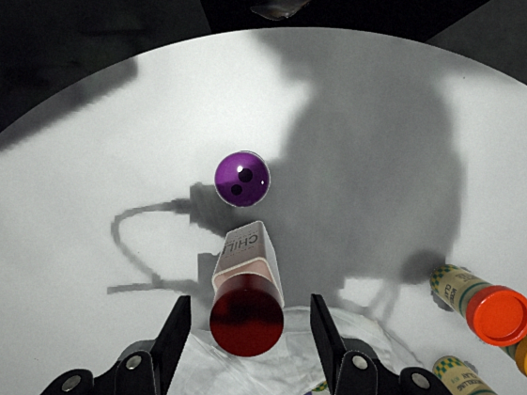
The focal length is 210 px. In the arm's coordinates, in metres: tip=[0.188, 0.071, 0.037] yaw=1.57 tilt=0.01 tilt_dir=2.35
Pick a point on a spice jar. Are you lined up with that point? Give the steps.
Spice jar: at (239, 257)
Where the gripper would land: (251, 295)
Error right in the picture: about -0.010 m
Error up in the picture: about 0.014 m
Picture right, in the arm's axes = (cos(yaw), sin(yaw)) = (cos(1.57), sin(1.57)) = (0.001, 1.000)
Picture up, in the arm's axes = (-sin(yaw), cos(yaw)) = (-1.000, 0.001)
Move = error right * picture right + error up * picture up = -0.010 * (0.001, 1.000) + 0.014 * (-1.000, 0.001) = (-0.014, -0.010) m
Goal = tip + move = (0.188, 0.071) + (-0.014, -0.010) = (0.174, 0.061) m
Length of the move = sqrt((-0.014)^2 + (-0.010)^2) = 0.017 m
Lined up (within 0.02 m)? 0.017 < 0.02, so yes
